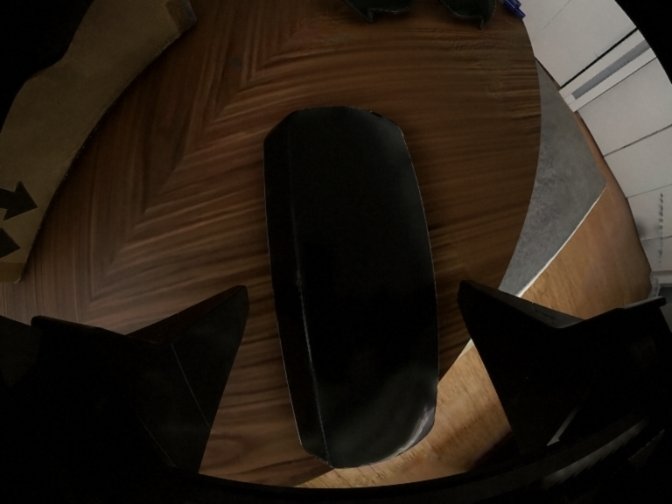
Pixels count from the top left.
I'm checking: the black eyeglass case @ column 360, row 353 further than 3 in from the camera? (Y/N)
Y
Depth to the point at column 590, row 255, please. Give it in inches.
48.0
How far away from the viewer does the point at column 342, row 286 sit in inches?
3.9
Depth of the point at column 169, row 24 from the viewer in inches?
4.6
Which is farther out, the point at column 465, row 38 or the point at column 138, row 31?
point at column 465, row 38
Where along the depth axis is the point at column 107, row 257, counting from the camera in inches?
4.8
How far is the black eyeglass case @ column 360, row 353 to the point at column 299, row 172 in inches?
2.7
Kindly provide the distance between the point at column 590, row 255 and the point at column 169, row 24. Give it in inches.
77.8
